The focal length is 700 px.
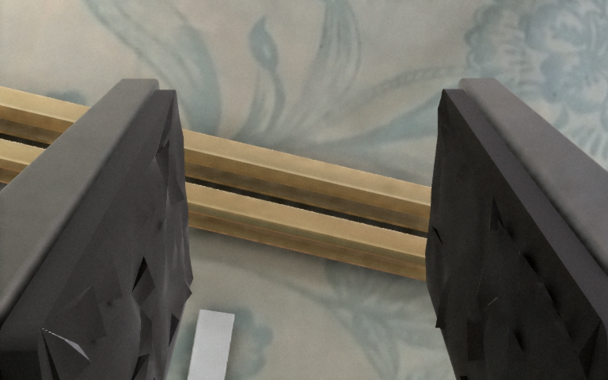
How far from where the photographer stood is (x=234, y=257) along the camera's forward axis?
21.4 centimetres

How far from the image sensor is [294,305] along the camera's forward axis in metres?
0.212

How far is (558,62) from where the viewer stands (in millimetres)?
236

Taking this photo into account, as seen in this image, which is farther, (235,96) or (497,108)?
(235,96)

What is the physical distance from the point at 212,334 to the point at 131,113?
0.149m

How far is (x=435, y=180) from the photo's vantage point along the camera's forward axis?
7.5 cm

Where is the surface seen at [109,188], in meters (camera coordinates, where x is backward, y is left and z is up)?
(-0.050, 0.014, 0.000)

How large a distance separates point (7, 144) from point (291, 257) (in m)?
0.088

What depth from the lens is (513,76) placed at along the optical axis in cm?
23.3

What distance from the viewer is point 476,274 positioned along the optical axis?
5.9 centimetres

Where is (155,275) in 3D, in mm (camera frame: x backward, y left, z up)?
(-59, 13, -7)

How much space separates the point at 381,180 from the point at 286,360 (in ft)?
0.198

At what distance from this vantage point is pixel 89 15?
0.227 meters

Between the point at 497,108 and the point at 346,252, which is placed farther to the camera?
the point at 346,252

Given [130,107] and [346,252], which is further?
[346,252]

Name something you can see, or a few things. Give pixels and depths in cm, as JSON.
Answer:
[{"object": "white block", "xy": [218, 337], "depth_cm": 20.3}]

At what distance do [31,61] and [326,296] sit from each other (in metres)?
0.119

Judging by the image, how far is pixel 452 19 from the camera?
23.6 cm
